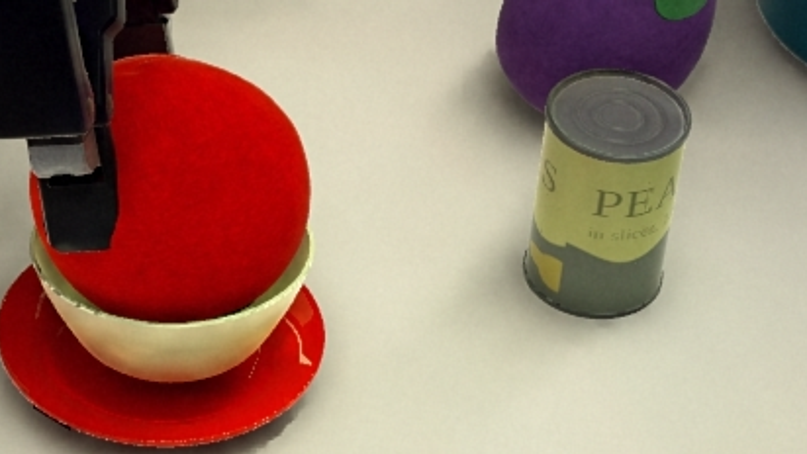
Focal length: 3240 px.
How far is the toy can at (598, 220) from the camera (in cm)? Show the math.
True size ~ 7.5 cm
Edges: (581, 316), (626, 70)
Size in the image = sqrt((626 - 581)**2 + (316 - 70)**2) = 250 px
Distance = focal length * true size / size in the image = 3240 * 7.5 / 250 = 97.2 cm
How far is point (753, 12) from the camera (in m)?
1.100
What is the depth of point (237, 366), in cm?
95.5
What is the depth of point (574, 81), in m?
0.966
